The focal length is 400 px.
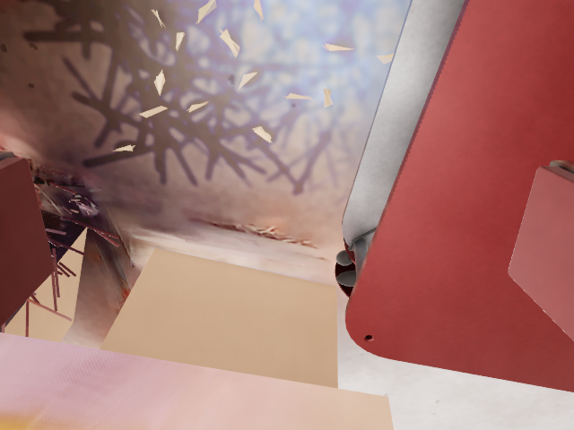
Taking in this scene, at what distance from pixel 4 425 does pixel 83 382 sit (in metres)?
0.09

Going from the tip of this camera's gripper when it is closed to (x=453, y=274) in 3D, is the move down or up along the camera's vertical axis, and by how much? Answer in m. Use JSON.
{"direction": "down", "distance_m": 0.061}

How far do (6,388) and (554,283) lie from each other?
24.89 inches

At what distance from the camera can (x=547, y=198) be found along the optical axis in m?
0.07

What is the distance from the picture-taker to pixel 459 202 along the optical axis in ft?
1.18

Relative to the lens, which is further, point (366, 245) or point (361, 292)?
point (366, 245)

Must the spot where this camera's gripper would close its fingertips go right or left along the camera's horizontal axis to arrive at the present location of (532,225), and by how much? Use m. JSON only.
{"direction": "right", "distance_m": 0.046}

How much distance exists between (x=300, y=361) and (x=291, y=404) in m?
0.19

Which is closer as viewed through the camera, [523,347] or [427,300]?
[427,300]

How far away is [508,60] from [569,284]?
279mm

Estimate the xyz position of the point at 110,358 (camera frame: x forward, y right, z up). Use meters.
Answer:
(0.560, -0.247, -0.202)

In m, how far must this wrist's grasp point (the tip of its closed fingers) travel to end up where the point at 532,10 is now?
0.29

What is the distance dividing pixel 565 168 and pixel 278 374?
703 millimetres

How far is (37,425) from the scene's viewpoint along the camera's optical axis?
480 mm

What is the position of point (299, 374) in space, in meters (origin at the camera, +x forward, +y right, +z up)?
(0.716, 0.022, -0.285)

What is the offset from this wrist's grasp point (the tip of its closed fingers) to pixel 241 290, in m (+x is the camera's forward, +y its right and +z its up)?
(0.765, -0.095, -0.159)

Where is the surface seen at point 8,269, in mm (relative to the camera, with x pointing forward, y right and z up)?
(65, -46, -9)

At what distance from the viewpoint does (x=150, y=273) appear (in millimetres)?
828

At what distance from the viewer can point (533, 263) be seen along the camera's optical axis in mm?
74

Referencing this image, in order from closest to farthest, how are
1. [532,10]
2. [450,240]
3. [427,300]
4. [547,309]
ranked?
[547,309], [532,10], [450,240], [427,300]

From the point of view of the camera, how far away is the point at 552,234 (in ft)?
0.23

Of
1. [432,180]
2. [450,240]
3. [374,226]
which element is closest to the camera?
[432,180]

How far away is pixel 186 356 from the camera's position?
2.294 ft

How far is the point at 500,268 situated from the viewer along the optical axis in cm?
40.2

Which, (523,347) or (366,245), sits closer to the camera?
(523,347)

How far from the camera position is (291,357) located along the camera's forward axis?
0.74 meters

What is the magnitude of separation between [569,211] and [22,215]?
9.2 cm
